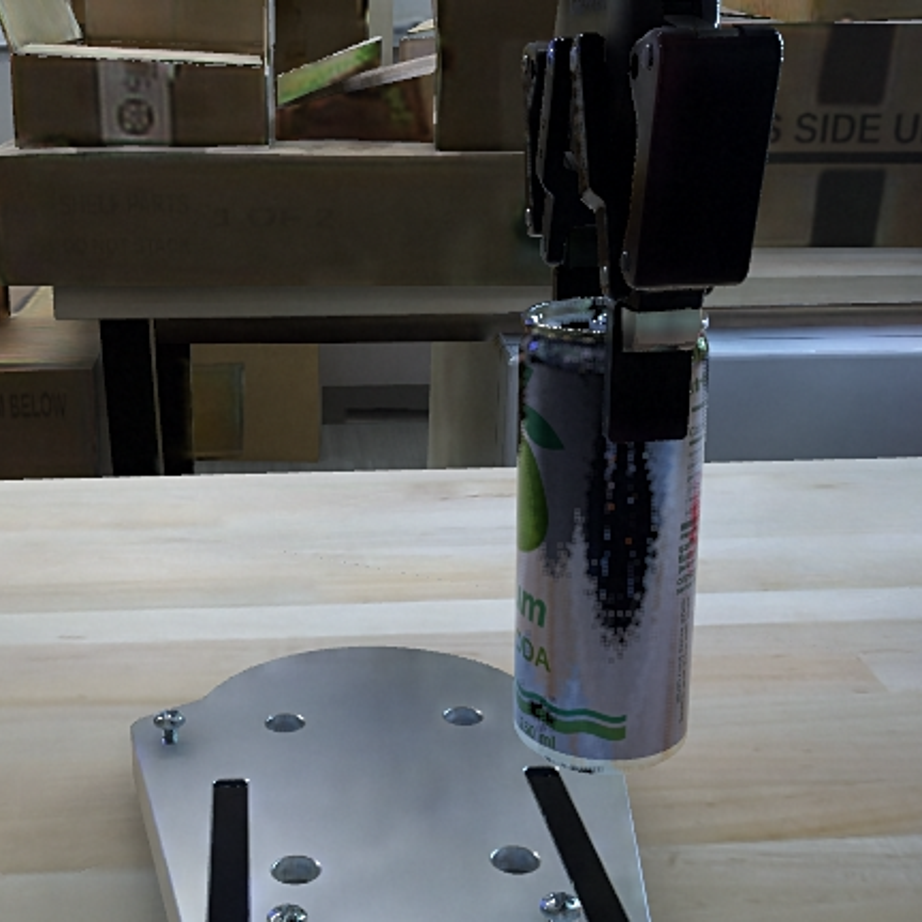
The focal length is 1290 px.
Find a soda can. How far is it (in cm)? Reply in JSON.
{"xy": [579, 639], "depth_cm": 36.8}
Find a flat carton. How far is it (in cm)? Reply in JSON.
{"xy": [267, 216], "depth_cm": 131.9}
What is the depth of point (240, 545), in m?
0.72
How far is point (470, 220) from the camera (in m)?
1.32
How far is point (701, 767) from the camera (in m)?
0.52
